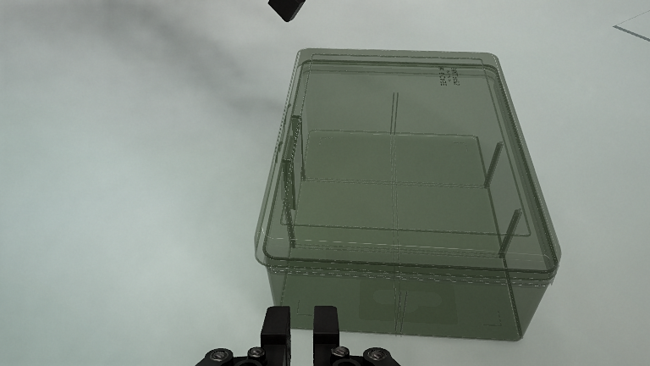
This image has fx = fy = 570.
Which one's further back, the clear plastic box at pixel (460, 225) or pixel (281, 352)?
It's the clear plastic box at pixel (460, 225).
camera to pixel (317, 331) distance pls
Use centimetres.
Maybe 16.6 centimetres.
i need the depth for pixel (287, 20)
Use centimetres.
35.0 centimetres from the camera.
